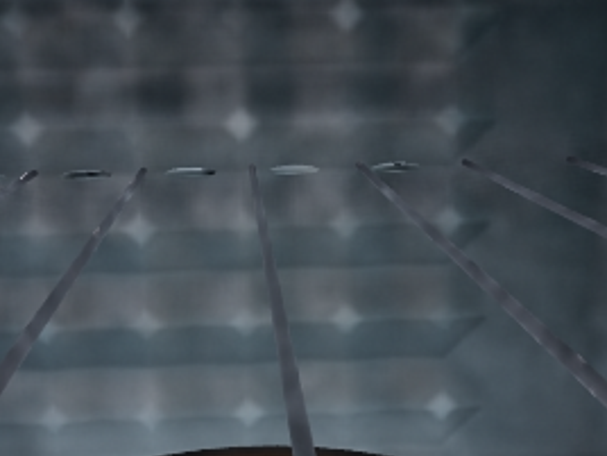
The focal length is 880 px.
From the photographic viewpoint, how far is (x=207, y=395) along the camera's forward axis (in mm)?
243

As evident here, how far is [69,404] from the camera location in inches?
9.42

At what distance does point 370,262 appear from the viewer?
0.240 m

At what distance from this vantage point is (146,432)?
24.2 centimetres

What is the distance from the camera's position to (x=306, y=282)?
0.787 feet

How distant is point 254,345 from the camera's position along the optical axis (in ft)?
0.789

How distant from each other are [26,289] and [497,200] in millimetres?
129

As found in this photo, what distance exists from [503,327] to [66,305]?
0.121 metres

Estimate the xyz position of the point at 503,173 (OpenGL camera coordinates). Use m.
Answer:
(0.053, 0.014, -0.237)

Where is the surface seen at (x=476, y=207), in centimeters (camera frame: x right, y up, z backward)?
(4.6, 0.5, -23.8)

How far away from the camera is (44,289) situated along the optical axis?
233mm

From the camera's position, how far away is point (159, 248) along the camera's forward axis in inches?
9.17

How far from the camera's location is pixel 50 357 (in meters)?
0.236

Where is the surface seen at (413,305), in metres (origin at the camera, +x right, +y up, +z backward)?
(0.030, -0.021, -0.242)

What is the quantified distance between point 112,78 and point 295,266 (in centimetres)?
6.9

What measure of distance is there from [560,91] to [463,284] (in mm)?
57
